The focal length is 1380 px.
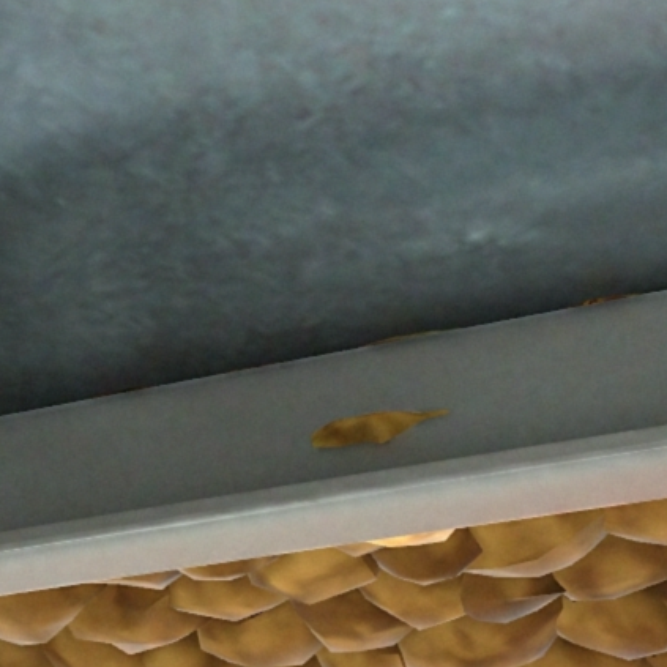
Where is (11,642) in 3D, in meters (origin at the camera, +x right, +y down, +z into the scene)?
(-0.063, 0.061, 0.266)

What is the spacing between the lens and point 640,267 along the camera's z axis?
0.205 meters

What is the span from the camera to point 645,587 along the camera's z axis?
0.255 m

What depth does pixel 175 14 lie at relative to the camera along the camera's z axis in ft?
0.546

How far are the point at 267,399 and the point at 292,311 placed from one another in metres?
0.015

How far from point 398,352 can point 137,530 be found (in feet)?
0.175

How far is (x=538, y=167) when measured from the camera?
0.618ft

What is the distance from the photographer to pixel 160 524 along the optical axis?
0.174 metres

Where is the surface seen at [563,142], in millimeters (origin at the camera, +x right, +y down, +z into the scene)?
(30, -25, 185)

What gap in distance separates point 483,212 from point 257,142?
34 mm

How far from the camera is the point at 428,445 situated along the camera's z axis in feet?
0.618

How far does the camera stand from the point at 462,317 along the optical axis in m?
0.215

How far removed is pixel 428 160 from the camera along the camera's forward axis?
0.187 m

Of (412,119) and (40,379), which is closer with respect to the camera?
(412,119)

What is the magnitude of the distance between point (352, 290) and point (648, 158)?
4.8cm

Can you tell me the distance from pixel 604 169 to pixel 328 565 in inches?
3.42

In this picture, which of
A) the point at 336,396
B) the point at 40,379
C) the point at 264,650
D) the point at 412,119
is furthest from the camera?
the point at 264,650

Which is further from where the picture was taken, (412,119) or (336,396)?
(336,396)

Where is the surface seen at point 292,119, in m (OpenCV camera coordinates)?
(-0.005, -0.028, 0.180)

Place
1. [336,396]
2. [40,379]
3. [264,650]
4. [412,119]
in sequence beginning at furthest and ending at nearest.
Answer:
[264,650]
[40,379]
[336,396]
[412,119]

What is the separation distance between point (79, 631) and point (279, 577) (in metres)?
0.046

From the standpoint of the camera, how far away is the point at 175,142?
0.183 m
